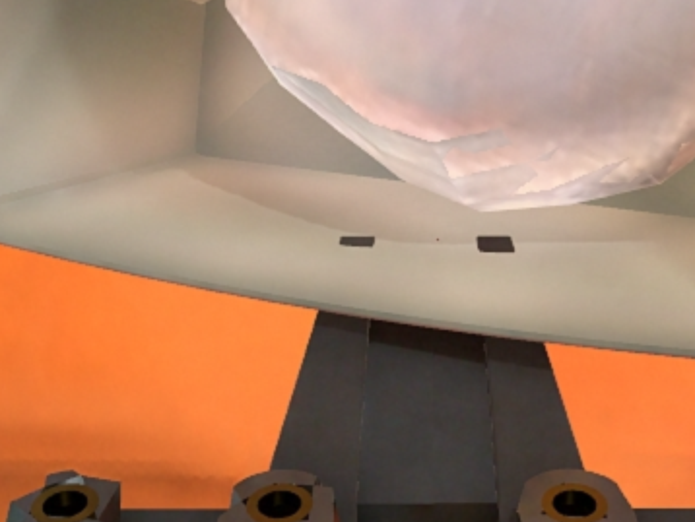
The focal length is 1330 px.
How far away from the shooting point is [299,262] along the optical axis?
171 mm

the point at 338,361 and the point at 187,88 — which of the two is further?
the point at 187,88

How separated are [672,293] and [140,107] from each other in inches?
3.63

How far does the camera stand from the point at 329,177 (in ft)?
0.69

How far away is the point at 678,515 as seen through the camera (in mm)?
126

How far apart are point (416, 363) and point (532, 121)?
0.110ft

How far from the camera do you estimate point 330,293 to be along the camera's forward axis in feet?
0.53

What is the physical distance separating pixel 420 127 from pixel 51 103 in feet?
0.19

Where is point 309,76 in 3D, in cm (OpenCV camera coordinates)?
(-0.5, -2.4, 17.2)

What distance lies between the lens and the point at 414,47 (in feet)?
0.52

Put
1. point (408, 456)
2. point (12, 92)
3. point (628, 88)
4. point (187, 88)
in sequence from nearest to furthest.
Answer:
point (408, 456) < point (628, 88) < point (12, 92) < point (187, 88)

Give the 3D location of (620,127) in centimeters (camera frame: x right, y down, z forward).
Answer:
(3.4, -1.7, 16.3)

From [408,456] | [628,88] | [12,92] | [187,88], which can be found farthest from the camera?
[187,88]

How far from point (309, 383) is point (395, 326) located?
1.6 centimetres

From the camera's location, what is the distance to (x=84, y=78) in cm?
19.8

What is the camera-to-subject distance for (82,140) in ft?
0.66

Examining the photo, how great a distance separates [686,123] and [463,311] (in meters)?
0.04

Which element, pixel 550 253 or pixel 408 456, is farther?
pixel 550 253

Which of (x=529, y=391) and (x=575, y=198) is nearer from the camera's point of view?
(x=529, y=391)

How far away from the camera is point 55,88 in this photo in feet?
0.63

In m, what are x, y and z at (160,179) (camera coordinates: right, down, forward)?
(-0.029, -0.013, 0.207)

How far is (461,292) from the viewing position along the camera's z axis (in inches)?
6.31
